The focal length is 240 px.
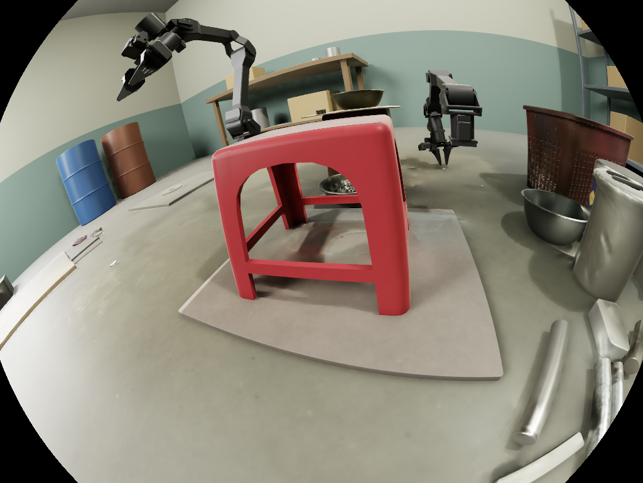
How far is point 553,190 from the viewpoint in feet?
1.558

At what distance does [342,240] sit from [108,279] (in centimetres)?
80.4

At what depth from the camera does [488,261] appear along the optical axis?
15.00 inches

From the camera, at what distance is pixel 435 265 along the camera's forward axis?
0.390 metres

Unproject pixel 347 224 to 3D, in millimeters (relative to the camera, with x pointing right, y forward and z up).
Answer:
(63, 572, 41)

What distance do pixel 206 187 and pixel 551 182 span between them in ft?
5.528

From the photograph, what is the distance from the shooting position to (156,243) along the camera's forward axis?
73.9 cm

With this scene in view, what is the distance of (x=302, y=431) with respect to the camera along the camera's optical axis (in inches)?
8.23

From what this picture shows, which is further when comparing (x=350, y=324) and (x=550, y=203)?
(x=550, y=203)

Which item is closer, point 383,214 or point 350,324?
point 383,214

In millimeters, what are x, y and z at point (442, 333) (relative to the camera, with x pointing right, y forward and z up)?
(164, 274, -124)

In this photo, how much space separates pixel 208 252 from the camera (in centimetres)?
60.3

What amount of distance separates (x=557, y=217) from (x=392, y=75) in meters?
2.406

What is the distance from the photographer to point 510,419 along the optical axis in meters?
0.152

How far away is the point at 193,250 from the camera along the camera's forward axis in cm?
63.1

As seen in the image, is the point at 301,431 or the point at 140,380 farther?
the point at 140,380

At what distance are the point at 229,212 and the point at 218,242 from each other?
1.155 ft
